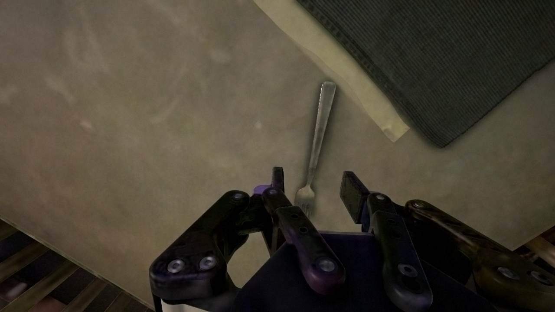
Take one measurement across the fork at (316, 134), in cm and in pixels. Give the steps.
True size ≈ 15.8 cm
Endpoints: (303, 204), (327, 81)
Size in pixels = √((327 − 303)² + (204 − 81)²) = 125 px
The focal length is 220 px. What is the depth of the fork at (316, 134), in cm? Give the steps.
Distance = focal length × true size / size in pixels = 220 × 15.8 / 125 = 27.8 cm
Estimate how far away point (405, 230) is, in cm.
8.8
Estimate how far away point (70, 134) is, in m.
0.265
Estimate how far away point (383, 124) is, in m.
0.262
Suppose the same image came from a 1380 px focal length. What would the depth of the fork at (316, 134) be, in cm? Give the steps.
Distance = focal length × true size / size in pixels = 1380 × 15.8 / 125 = 174.4 cm
